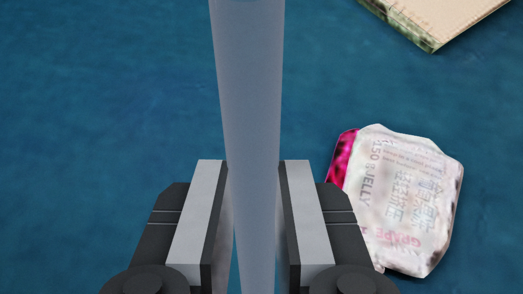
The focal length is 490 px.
### Work out how far the gripper fingertips are from the notebook @ (371, 8). No need to be exact.
45 centimeters

